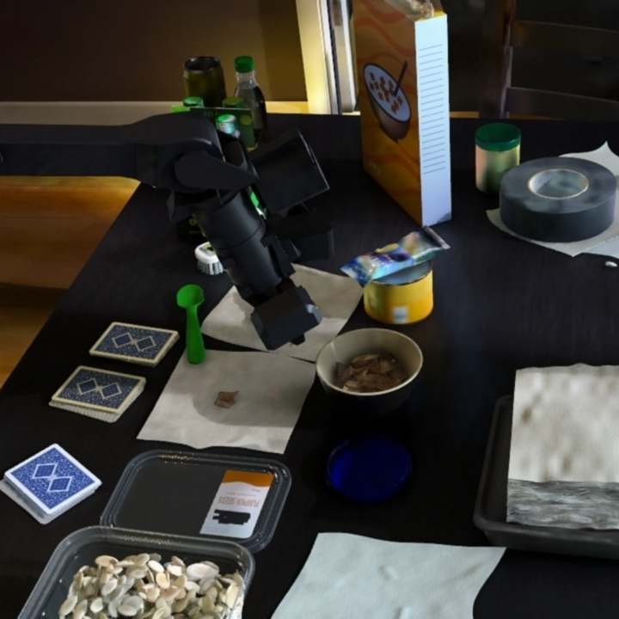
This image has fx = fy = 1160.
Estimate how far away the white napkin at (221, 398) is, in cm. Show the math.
Physical size ≈ 16.3 cm
Edge pixels: (160, 395), (303, 404)
Size in the image = √((303 − 160)² + (404 − 395)²) = 143 px
Depth = focal length × physical size ÷ size in the image = 1160 × 16.3 ÷ 143 = 132.2 cm
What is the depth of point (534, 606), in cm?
102.9
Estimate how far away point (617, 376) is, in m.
1.147
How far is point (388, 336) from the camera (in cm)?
127.0
